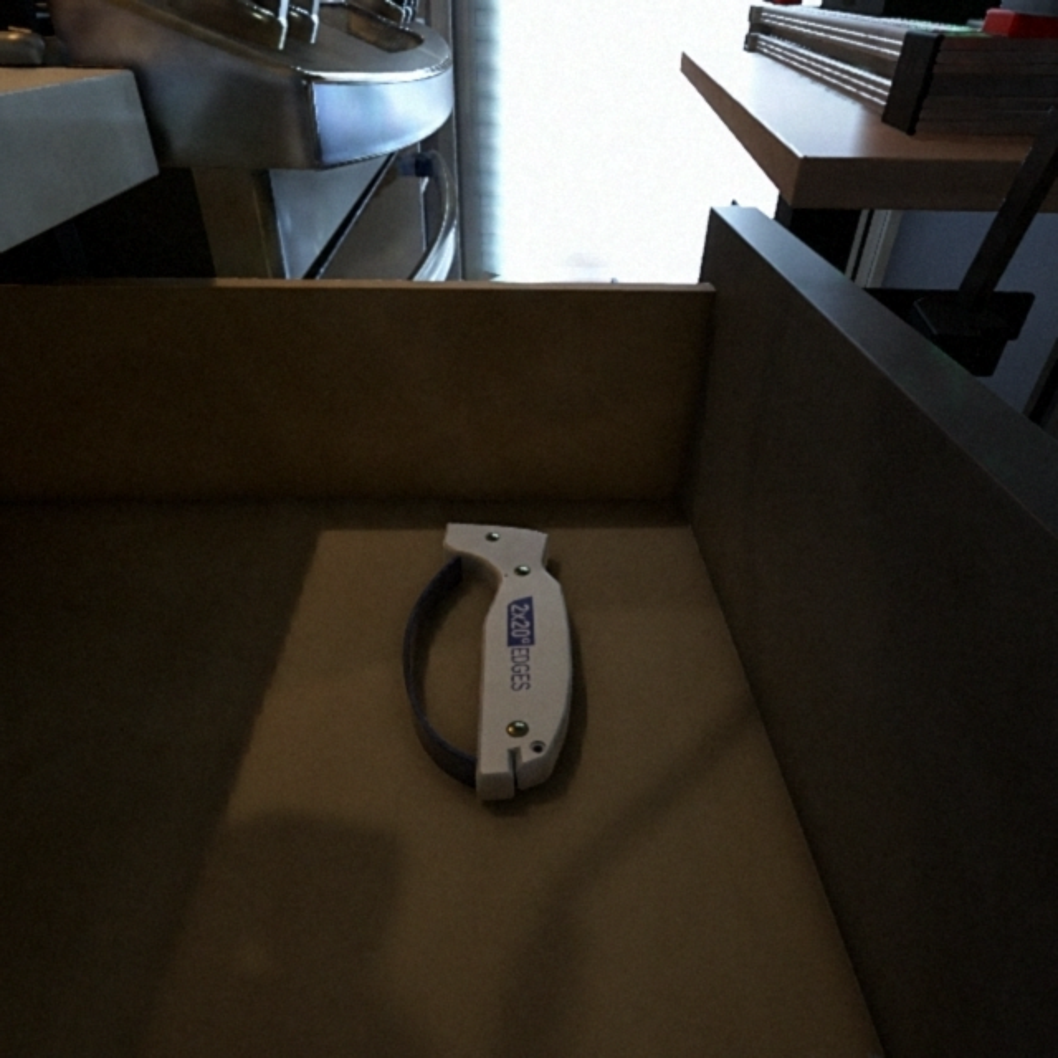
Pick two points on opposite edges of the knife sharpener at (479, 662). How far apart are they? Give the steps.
Real size ≈ 6.2 cm
Edge pixels: (403, 662), (571, 662)
Size in pixels = 571 − 403 = 168 px
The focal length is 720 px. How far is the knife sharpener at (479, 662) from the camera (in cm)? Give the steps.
Depth = focal length × real size ÷ size in pixels = 720 × 6.2 ÷ 168 = 26.6 cm
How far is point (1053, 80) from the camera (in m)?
0.325
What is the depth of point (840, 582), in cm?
20.4
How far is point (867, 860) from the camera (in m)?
0.189
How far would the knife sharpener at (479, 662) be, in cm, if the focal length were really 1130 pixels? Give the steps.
Depth = focal length × real size ÷ size in pixels = 1130 × 6.2 ÷ 168 = 41.7 cm
